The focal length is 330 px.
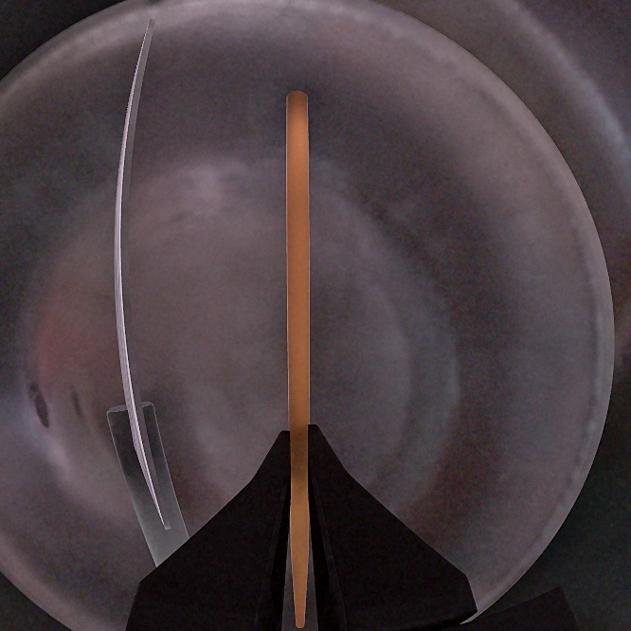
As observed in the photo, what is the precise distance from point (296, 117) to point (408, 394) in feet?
0.436

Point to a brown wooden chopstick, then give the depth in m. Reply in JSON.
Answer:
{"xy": [297, 297], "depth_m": 0.098}

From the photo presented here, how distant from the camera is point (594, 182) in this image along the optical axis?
0.501 ft

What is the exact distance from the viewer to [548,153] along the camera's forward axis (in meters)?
0.079

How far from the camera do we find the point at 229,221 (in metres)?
0.144

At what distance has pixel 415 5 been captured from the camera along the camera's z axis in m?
0.134

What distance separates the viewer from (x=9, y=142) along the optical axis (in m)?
0.081

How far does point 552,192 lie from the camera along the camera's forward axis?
0.275 feet

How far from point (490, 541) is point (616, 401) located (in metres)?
0.128

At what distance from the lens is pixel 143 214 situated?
0.139 meters

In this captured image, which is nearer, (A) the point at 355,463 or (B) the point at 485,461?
(B) the point at 485,461

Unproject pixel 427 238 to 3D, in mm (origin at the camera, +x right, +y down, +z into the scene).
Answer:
(50, -34, 138)

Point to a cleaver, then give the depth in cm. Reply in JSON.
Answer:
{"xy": [125, 431], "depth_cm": 11.9}

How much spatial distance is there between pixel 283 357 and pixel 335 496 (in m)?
0.095

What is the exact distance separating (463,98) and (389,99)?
1.12 inches

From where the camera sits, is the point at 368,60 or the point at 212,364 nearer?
the point at 368,60

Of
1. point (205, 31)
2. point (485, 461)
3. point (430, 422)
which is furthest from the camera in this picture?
point (430, 422)

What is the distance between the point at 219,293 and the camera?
14.7 cm

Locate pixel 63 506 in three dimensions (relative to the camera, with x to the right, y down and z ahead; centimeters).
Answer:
(-15.2, 11.7, 13.2)
